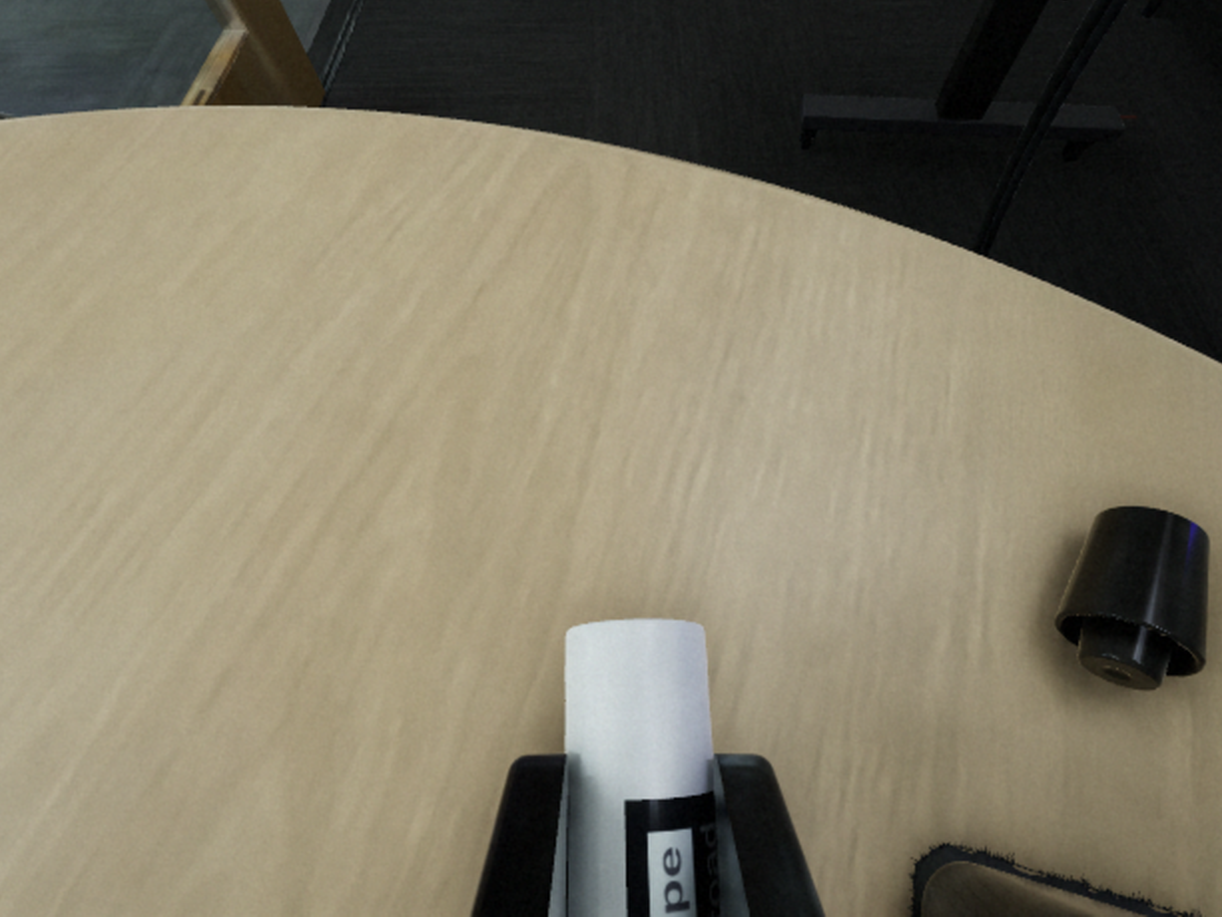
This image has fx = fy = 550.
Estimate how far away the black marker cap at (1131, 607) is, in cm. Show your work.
Physical size ≈ 3.0 cm
Opposite edges: (1129, 687), (1134, 506)
Apparent size = √((1134 - 1129)² + (687 - 506)²) = 181 px
Depth = focal length × physical size / apparent size = 550 × 3.0 / 181 = 9.1 cm
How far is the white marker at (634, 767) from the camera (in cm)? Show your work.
Physical size ≈ 1.6 cm
Opposite edges: (568, 768), (713, 767)
Apparent size = √((713 - 568)² + (768 - 767)²) = 145 px
Depth = focal length × physical size / apparent size = 550 × 1.6 / 145 = 6.1 cm
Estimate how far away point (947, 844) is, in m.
0.084
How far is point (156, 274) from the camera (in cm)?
13.9
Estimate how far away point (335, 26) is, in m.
1.385
